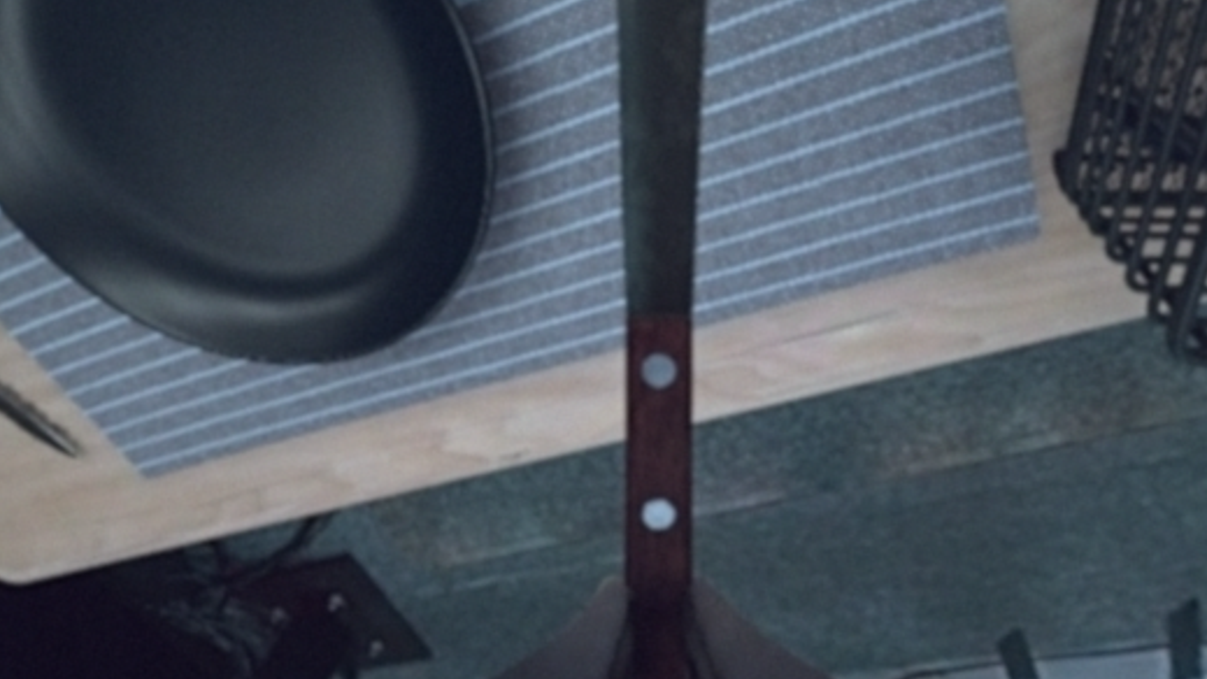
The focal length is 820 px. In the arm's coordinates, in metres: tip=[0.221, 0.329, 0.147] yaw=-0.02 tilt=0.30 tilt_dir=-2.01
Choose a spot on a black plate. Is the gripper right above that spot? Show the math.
Black plate: at (303, 33)
Going straight down, the gripper lands at: (714, 222)
Error right in the image ≈ -0.143 m
Error up in the image ≈ 0.066 m
Image right, in the arm's axes = (cos(yaw), sin(yaw)) = (cos(-0.02), sin(-0.02)) = (1.000, -0.020)
Image up, in the arm's axes = (-sin(yaw), cos(yaw)) = (0.020, 1.000)
Move = error right * image right + error up * image up = -0.143 * (1.000, -0.020) + 0.066 * (0.020, 1.000) = (-0.142, 0.069) m
Goal = tip + move = (0.221, 0.329) + (-0.142, 0.069) = (0.079, 0.398) m
Distance to move = sqrt((-0.142)^2 + 0.069^2) = 0.158 m
Lined up (within 0.02 m)? 0.158 >= 0.02, so no
